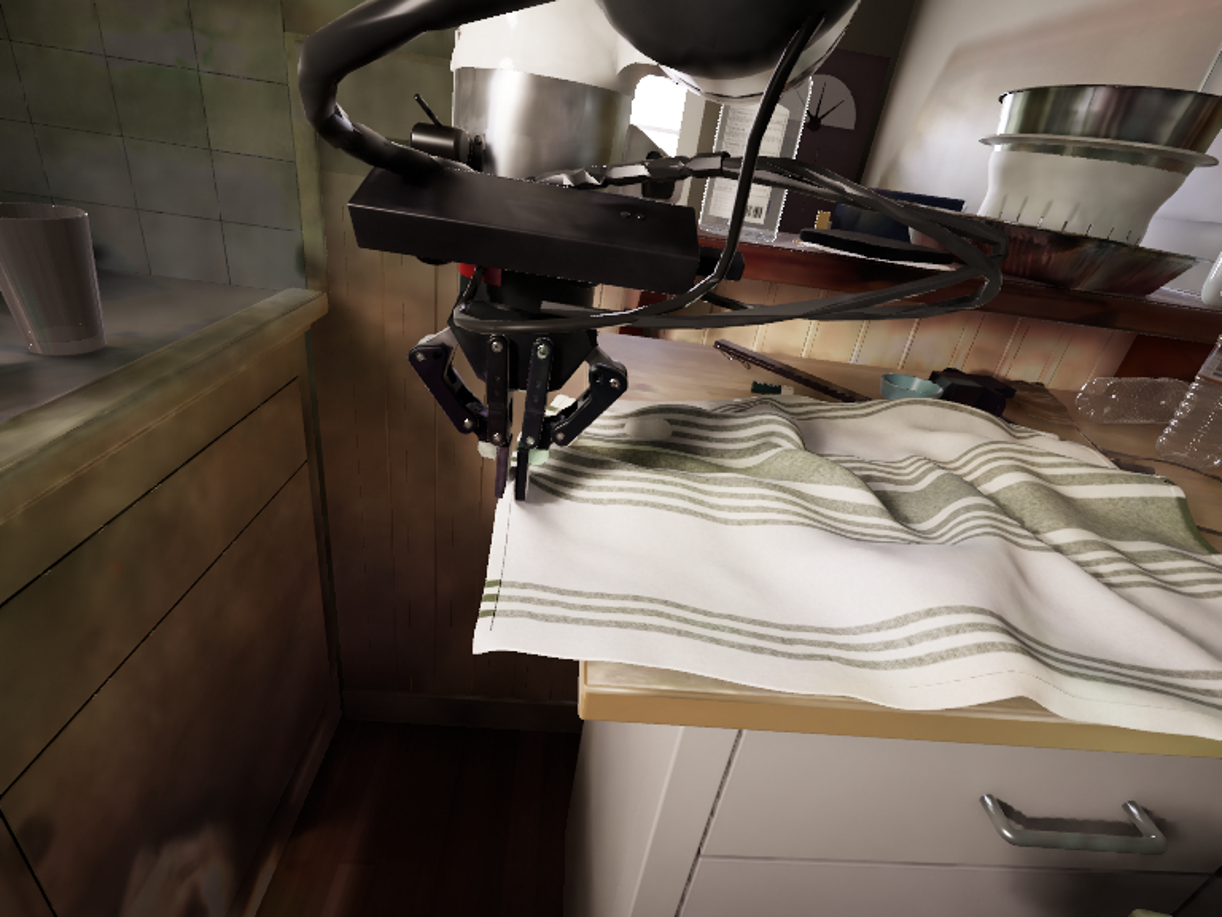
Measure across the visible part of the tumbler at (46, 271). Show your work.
True span: about 14.2 cm
Edge pixels: (36, 204), (59, 354)
Span in pixels = sqrt((59 - 36)^2 + (354 - 204)^2) = 152 px
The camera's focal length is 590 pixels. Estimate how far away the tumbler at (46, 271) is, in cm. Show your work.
Distance = focal length * true span / span in pixels = 590 * 14.2 / 152 = 55.1 cm
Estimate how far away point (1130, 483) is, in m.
0.515
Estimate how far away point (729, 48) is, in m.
0.176
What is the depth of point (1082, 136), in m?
0.707
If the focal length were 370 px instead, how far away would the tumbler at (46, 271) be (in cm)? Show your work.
Distance = focal length * true span / span in pixels = 370 * 14.2 / 152 = 34.6 cm
